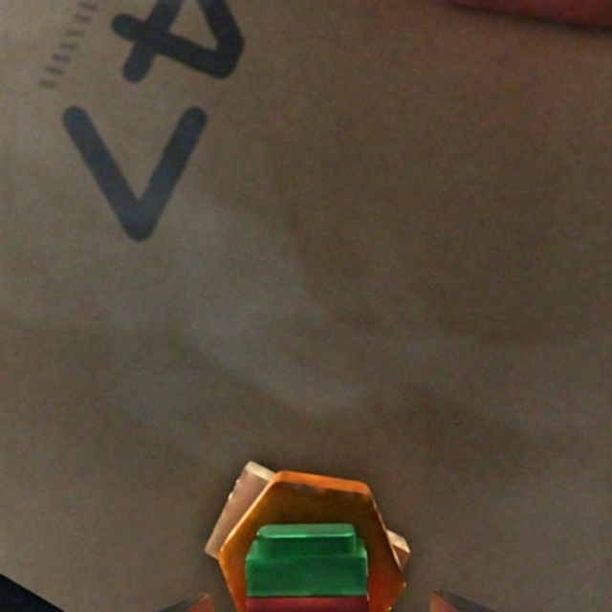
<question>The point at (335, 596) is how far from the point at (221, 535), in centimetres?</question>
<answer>4.7</answer>
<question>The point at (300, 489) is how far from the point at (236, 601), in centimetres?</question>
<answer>3.6</answer>
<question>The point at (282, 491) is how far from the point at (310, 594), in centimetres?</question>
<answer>2.8</answer>
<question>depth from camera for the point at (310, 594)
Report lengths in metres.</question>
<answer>0.153</answer>
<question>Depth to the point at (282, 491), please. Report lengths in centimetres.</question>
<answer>17.1</answer>
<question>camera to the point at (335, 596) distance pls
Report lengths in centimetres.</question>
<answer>15.3</answer>
